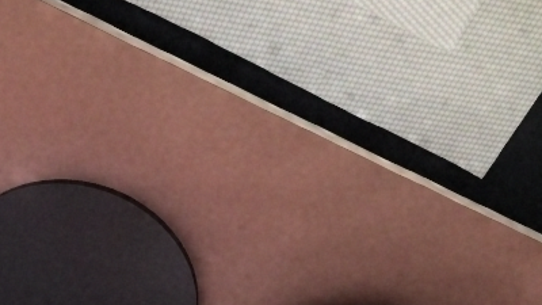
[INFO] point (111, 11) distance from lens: 0.259 m
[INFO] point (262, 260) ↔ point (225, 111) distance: 0.062 m
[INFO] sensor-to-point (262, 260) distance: 0.251 m
